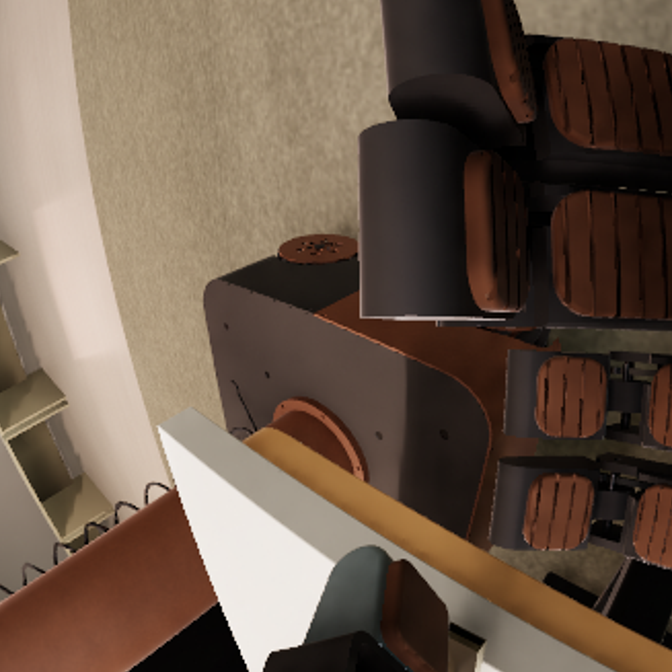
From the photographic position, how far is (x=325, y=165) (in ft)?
2.94

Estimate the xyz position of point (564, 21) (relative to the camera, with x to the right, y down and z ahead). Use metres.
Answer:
(0.289, -0.411, 0.517)

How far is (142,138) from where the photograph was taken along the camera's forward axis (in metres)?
1.29

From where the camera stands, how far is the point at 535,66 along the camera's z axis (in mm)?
70

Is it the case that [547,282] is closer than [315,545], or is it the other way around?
[547,282]

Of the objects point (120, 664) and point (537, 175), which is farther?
point (120, 664)

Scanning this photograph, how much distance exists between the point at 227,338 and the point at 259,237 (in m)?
0.37

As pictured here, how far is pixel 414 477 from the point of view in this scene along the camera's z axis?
0.63 meters

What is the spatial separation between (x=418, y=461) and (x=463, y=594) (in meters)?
0.49

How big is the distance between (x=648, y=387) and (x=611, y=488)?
2.6cm

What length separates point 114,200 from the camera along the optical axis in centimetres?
156.9

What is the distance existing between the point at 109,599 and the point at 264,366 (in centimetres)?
41.6

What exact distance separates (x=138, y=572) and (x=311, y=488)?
428 millimetres

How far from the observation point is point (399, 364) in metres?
0.57

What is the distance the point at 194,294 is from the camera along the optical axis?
142.3 cm

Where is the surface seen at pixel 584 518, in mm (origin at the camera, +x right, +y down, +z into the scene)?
(56, 40, 97)

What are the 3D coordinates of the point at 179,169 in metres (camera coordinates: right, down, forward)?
(-0.404, -0.439, 1.225)

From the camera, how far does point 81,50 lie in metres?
1.36

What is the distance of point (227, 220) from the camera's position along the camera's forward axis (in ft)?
3.84

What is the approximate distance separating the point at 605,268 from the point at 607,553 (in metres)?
0.94

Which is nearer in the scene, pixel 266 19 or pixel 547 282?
pixel 547 282

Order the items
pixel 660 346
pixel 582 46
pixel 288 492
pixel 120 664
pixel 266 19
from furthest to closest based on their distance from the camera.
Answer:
1. pixel 266 19
2. pixel 660 346
3. pixel 120 664
4. pixel 288 492
5. pixel 582 46

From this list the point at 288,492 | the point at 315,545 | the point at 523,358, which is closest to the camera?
the point at 523,358
